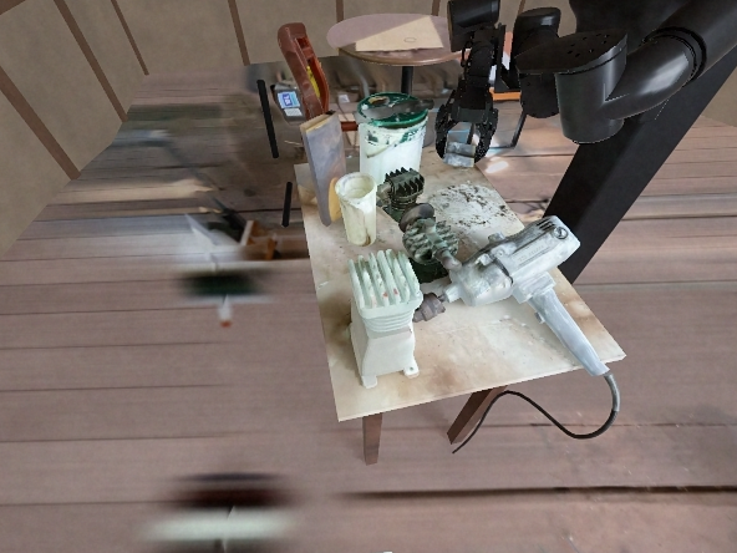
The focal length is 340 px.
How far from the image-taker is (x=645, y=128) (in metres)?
0.825

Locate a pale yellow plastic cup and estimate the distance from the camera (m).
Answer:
(362, 186), 0.814 m

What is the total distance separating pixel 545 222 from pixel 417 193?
0.305m

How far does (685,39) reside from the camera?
420 millimetres

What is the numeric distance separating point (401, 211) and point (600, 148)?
562 mm

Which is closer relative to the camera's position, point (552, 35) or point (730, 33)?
point (730, 33)

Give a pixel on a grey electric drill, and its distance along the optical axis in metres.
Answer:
(497,268), 0.666 metres

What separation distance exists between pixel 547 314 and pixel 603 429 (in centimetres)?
23.7

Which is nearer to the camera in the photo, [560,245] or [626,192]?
[560,245]

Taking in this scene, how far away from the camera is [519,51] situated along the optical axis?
60.9cm

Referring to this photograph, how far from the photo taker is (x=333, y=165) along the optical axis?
2.743ft

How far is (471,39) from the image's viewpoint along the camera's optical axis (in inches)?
33.76

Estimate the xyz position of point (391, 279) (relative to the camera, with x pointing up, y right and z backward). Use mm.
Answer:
(-3, 32, -487)

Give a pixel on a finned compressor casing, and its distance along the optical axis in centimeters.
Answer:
(381, 341), 54.8 centimeters

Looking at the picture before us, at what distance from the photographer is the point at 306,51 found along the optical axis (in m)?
1.443

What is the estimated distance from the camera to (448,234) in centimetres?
72.2

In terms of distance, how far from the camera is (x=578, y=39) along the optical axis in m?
0.453

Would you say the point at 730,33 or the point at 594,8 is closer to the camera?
the point at 730,33

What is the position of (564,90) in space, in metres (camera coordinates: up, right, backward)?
(0.250, 0.261, -0.461)

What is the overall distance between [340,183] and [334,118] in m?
0.159

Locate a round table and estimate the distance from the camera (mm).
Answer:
[397,59], 2442 mm
